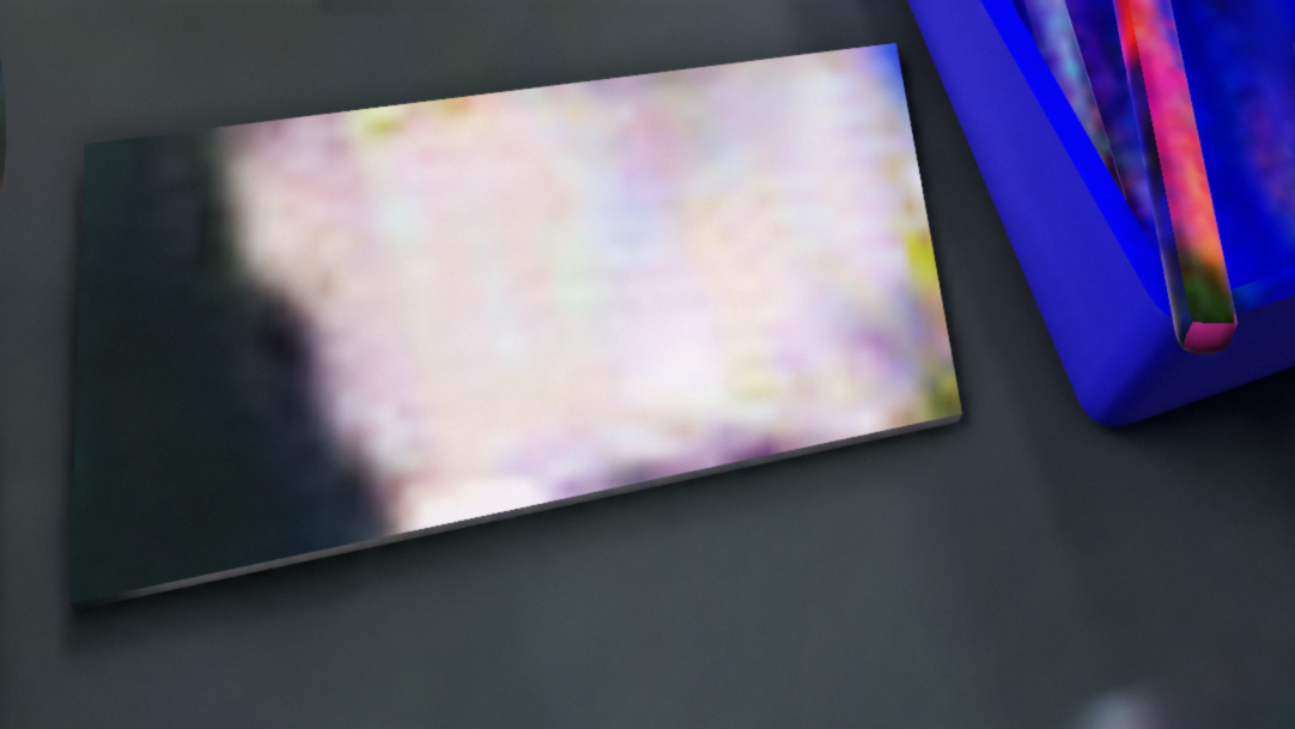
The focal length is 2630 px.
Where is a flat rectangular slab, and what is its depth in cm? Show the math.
Pixel: (632, 345)
Edges: (76, 377), (928, 225)
Size in pixels = √((928 - 76)² + (377 - 225)²) = 865 px
Real size ≈ 11.7 cm
Distance from the camera = focal length · real size / size in pixels = 2630 · 11.7 / 865 = 35.6 cm
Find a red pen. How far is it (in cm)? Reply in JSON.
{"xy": [1150, 65], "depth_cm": 32.7}
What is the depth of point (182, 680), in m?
0.344
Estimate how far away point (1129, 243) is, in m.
0.317
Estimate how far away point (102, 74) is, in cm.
36.6
